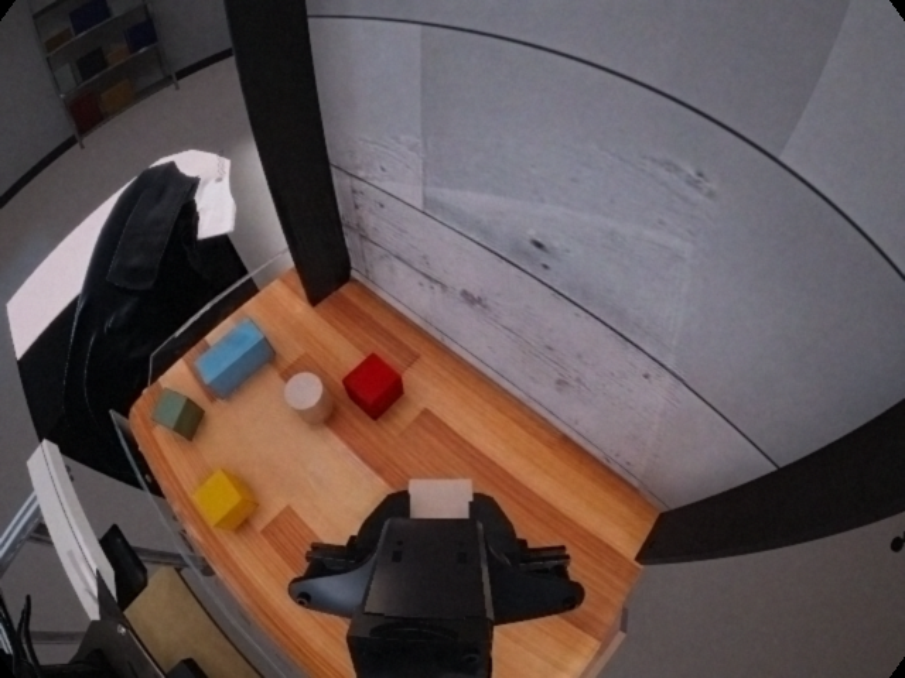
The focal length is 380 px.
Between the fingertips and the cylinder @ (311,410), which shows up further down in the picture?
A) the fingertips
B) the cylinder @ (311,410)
A
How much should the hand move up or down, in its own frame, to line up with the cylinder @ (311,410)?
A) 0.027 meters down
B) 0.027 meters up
B
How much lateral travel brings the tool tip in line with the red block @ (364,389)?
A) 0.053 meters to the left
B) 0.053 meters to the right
A
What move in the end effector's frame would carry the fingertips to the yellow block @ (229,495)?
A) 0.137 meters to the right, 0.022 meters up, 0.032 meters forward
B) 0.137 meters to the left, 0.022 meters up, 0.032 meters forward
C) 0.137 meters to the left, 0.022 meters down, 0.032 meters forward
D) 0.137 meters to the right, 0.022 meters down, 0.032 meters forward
C
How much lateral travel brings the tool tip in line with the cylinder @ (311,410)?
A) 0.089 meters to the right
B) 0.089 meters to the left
B
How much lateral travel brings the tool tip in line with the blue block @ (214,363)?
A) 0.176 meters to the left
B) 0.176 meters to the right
A
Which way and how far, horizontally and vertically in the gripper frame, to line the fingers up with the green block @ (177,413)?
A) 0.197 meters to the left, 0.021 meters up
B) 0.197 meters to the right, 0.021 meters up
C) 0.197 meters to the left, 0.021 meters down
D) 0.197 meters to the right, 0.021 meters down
A
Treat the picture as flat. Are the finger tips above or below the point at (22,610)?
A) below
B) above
B
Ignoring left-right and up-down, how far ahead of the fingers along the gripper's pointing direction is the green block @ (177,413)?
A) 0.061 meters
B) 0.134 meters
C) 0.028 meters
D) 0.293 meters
A
